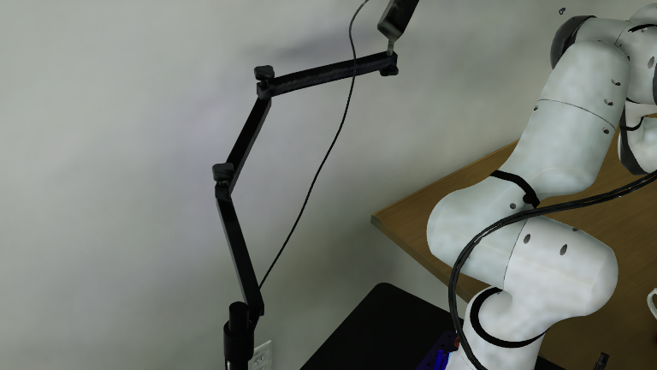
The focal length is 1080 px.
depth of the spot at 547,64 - 247 centimeters
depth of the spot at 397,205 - 235 centimeters
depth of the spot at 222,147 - 192 centimeters
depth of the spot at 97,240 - 184 centimeters
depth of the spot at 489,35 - 226 centimeters
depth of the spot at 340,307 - 246 centimeters
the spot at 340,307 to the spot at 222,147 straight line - 68 centimeters
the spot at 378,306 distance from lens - 186 centimeters
